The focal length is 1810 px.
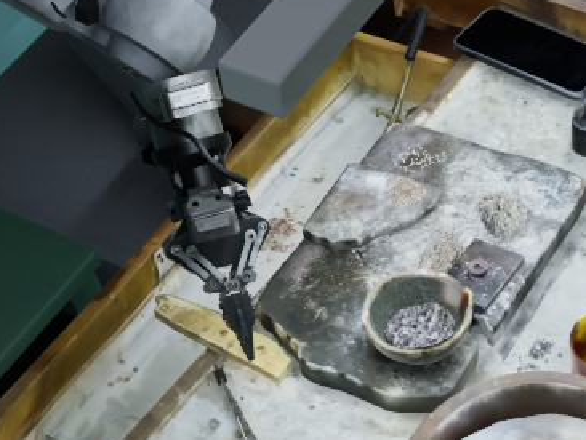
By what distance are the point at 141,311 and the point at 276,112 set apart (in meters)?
0.821

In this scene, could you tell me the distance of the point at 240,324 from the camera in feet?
5.171

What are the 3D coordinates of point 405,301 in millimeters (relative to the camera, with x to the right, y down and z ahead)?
(101, 73, 1624)

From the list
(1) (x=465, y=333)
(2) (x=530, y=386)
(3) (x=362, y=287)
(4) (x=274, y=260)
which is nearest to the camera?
(2) (x=530, y=386)

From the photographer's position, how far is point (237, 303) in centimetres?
157.6

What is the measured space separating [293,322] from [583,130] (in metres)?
0.354

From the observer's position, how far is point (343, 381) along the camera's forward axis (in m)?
1.608

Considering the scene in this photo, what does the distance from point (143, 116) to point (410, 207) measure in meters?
0.293

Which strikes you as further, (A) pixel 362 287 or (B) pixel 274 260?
(B) pixel 274 260

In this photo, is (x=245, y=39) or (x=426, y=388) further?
(x=426, y=388)

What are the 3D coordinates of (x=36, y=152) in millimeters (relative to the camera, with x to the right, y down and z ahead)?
(-354, -92, 2540)

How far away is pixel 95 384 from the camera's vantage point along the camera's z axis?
182.0 cm

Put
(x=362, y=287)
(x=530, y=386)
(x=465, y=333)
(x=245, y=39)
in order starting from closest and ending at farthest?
(x=245, y=39), (x=530, y=386), (x=465, y=333), (x=362, y=287)

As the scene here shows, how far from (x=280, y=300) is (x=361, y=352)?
10.2 cm

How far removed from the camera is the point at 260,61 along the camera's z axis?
1060mm

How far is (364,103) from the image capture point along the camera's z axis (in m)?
2.067

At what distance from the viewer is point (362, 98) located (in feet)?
6.804

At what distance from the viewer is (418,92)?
2.039 meters

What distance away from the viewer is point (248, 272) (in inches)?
62.05

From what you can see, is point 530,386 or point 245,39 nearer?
point 245,39

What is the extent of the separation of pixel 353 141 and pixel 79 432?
1.544 feet

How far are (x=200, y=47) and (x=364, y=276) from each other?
27.2 cm

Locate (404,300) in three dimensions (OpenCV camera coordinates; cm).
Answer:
(10.0, 7.2, 162.4)
